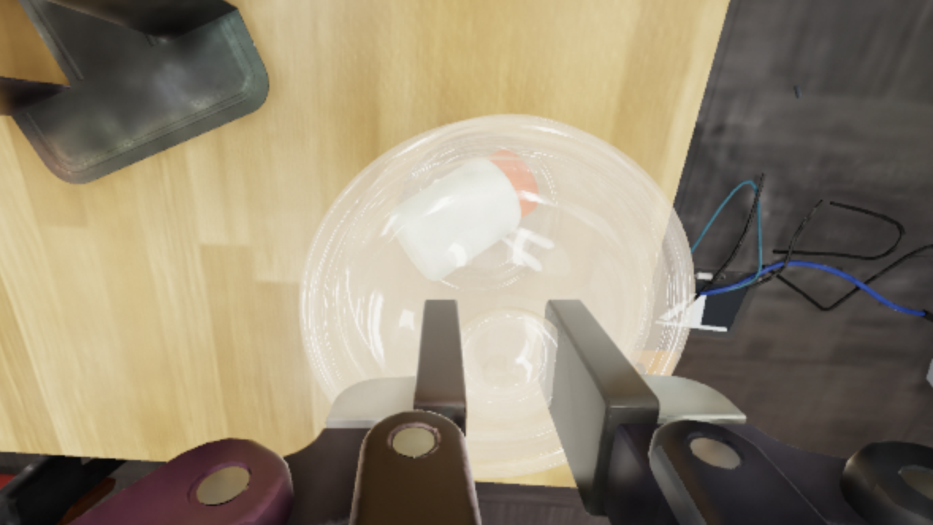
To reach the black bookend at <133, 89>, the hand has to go left.
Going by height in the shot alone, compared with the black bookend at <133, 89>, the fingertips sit lower.
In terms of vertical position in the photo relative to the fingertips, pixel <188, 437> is further down.
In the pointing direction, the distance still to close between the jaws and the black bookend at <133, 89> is 12.4 cm.
